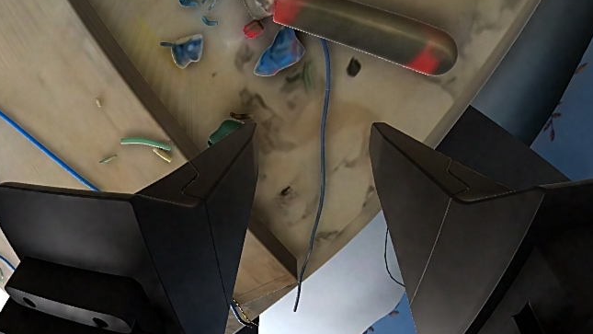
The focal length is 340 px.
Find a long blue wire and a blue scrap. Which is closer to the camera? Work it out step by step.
Long blue wire: at (320, 207), depth ≈ 28.2 cm
Blue scrap: at (269, 63), depth ≈ 23.2 cm
Comparison: 23.2 < 28.2
Closer to the camera: blue scrap
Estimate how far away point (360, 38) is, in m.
0.206
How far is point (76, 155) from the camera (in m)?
0.240
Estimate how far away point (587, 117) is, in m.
0.449
